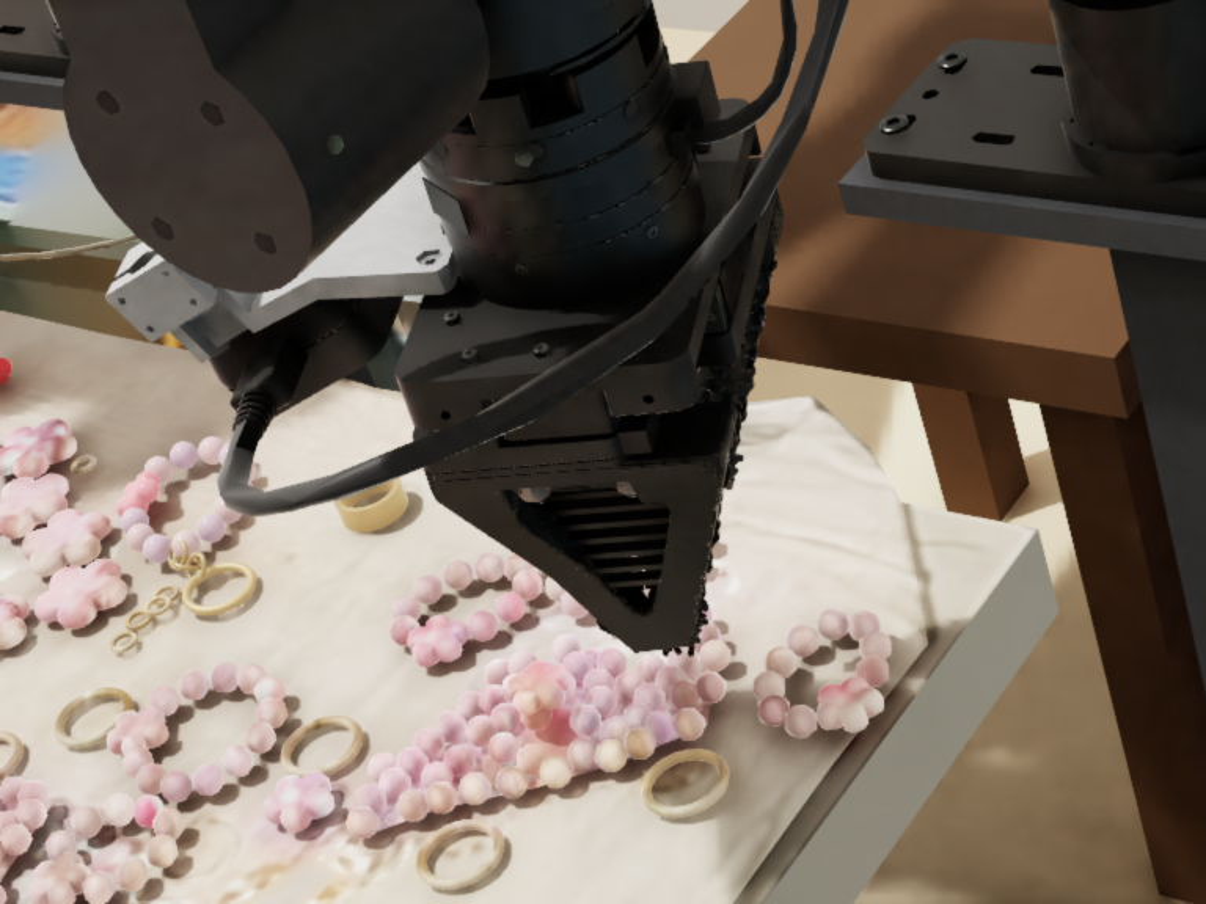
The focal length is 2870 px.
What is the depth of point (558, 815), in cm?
72.3
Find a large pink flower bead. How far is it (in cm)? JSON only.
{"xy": [46, 556], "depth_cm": 85.8}
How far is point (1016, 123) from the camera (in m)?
0.909
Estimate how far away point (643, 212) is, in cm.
60.9
